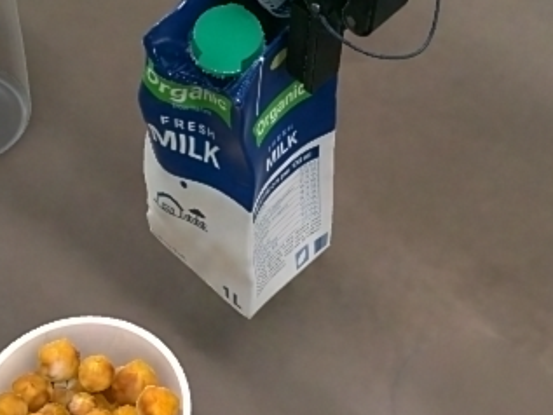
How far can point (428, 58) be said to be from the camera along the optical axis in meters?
1.019

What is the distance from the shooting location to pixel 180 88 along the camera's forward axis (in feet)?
2.046

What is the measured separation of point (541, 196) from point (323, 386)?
0.213m

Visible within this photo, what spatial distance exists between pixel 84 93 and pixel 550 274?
0.343 meters

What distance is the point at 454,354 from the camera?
87.9cm

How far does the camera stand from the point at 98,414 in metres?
0.770

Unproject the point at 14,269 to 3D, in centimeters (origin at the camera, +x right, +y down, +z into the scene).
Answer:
(-16.3, 3.8, 89.8)

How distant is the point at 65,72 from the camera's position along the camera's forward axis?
991 mm

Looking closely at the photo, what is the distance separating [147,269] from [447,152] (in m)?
0.225

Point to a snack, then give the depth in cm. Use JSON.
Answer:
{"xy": [136, 374], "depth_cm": 79.1}

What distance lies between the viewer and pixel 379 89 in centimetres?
99.9

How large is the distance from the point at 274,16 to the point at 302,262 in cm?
18.0

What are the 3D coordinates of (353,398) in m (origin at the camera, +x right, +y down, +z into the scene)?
(0.047, 0.116, 0.859)

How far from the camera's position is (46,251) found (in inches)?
35.68

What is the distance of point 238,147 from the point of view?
0.628 m
